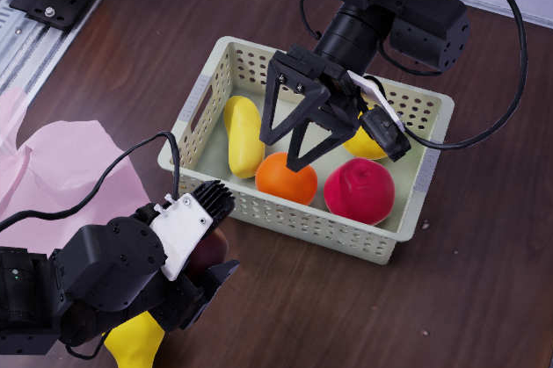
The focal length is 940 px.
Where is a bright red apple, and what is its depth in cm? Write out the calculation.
Location: (362, 191)
Endpoints: (326, 179), (394, 200)
Size in pixels = √((394 − 326)² + (200 − 179)²) = 71 px
Real size ≈ 8.1 cm
Depth = focal length × real size ÷ size in pixels = 940 × 8.1 ÷ 71 = 107.2 cm
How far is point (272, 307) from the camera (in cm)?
105.7
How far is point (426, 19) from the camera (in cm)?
89.7
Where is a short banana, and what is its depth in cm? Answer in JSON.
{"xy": [249, 119], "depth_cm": 114.9}
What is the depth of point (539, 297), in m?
1.055
